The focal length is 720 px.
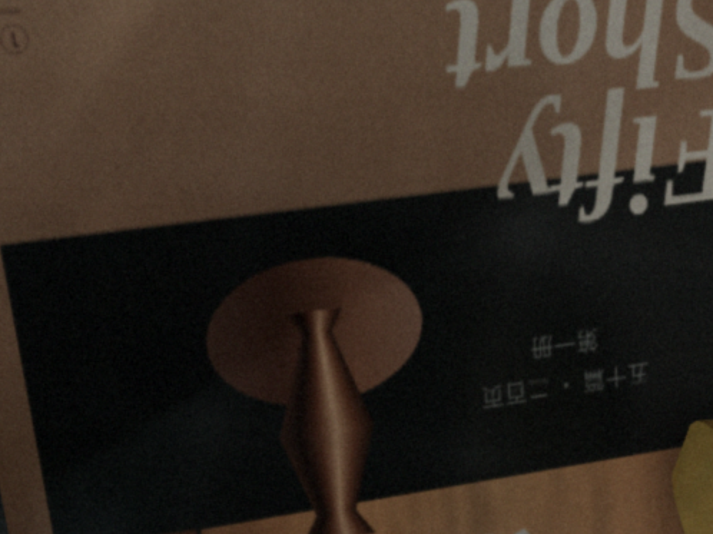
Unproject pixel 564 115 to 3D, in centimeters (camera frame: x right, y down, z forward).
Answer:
(2.9, -2.1, 10.1)

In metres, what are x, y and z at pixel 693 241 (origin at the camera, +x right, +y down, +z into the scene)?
(0.049, -0.004, 0.108)

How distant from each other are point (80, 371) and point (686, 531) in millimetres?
83

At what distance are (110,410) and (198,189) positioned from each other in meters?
0.032

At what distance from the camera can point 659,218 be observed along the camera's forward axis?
107mm

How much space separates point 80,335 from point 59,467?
0.73 inches

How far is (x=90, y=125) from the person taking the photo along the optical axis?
90 mm

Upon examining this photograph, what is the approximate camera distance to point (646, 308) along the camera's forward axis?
4.28 inches

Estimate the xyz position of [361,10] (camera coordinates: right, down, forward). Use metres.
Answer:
(0.001, -0.033, 0.094)

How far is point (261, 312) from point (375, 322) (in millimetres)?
16

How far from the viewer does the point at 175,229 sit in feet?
0.309

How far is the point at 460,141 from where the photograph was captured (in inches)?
3.91

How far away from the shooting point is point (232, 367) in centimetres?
9.9

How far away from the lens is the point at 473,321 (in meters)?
0.104

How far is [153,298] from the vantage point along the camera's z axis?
0.313ft

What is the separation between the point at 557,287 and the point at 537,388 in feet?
0.050

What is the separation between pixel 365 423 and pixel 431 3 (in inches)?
2.30

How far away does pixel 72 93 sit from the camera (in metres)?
0.089
